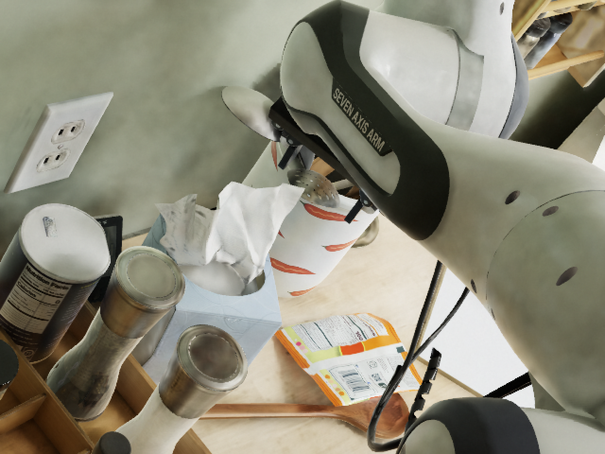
* **closer to camera (the canister at (x=43, y=268) vs the food packet at (x=349, y=345)):** the canister
* **closest between point (x=598, y=146) and point (x=250, y=225):** point (x=250, y=225)
* **distance from camera to the pepper grinder at (x=77, y=373):** 3.8 feet
* **est. distance the slotted cooking utensil at (x=321, y=191) to the pepper grinder at (x=77, y=373):** 0.9 feet
* **which farther point (x=146, y=70) or point (x=267, y=157):** point (x=267, y=157)
* **estimated 3D distance, the food packet at (x=349, y=345) to the canister at (x=43, y=268):** 1.3 feet
